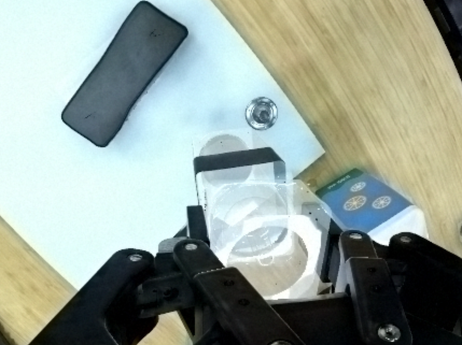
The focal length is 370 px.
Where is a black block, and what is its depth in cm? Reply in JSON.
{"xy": [144, 63], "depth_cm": 29.2}
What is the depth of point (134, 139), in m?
0.34
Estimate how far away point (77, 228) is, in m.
0.36
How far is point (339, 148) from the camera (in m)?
0.35
